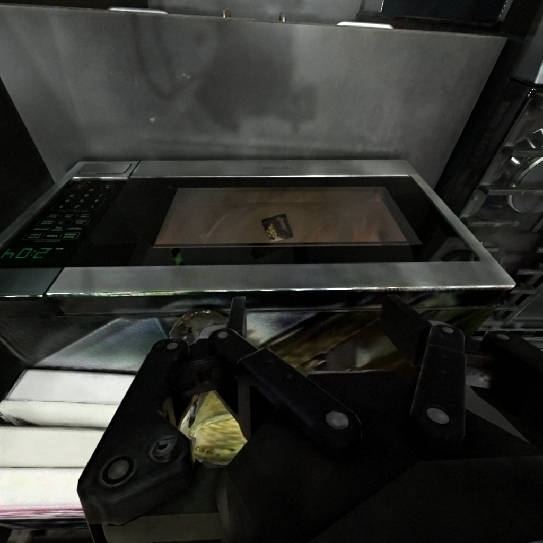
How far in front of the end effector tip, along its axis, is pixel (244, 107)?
0.339 metres
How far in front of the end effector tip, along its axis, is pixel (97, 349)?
0.129 metres
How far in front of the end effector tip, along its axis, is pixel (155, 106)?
0.341 metres
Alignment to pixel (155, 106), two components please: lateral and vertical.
Left by 0.184 metres / up by 0.170 metres
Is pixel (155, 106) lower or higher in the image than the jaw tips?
Higher
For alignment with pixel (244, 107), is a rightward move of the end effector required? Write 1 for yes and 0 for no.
0
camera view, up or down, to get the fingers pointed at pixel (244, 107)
Up
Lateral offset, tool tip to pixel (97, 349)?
Left by 0.216 metres
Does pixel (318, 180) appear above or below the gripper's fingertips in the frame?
Above
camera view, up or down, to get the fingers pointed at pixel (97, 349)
Down
